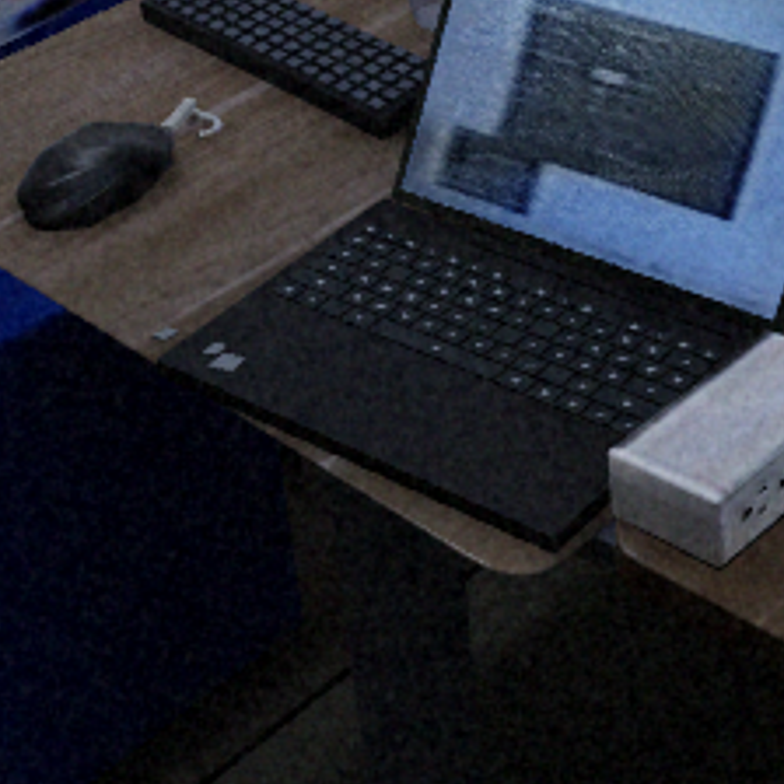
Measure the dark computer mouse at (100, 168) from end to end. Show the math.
Physical size ≈ 11.8 cm
Edge pixels: (21, 212), (164, 133)
Size in the image = √((164 − 21)² + (212 − 133)²) = 163 px
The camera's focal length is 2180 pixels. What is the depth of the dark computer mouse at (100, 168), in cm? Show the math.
Depth = focal length × physical size ÷ size in the image = 2180 × 11.8 ÷ 163 = 157.8 cm
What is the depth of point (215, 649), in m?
2.28
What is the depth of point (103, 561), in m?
2.12
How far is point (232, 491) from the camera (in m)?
2.22
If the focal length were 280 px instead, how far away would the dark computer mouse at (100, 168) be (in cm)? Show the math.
Depth = focal length × physical size ÷ size in the image = 280 × 11.8 ÷ 163 = 20.3 cm
